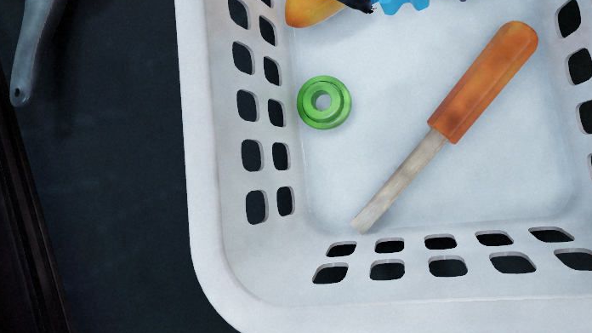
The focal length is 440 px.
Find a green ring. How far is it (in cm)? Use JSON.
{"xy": [331, 86], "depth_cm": 26.6}
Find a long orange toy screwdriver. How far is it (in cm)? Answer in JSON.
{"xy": [453, 119], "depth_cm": 24.0}
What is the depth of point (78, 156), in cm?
33.0
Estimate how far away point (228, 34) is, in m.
0.21
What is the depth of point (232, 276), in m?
0.17
